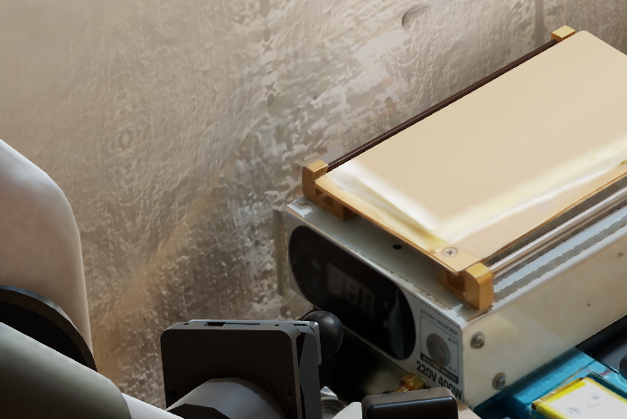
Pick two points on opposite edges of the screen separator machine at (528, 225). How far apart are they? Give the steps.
True span ≈ 15.5 cm
Endpoints: (450, 96), (595, 333)
Apparent span = √((595 - 450)² + (333 - 96)²) = 278 px
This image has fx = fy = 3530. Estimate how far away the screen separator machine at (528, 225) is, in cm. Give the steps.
Depth = focal length · true span / apparent span = 3530 · 15.5 / 278 = 196.8 cm
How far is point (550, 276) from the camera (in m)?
1.825
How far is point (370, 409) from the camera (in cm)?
159.1
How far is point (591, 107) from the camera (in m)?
1.905
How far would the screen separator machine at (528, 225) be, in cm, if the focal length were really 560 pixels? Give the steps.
Depth = focal length · true span / apparent span = 560 · 15.5 / 278 = 31.2 cm
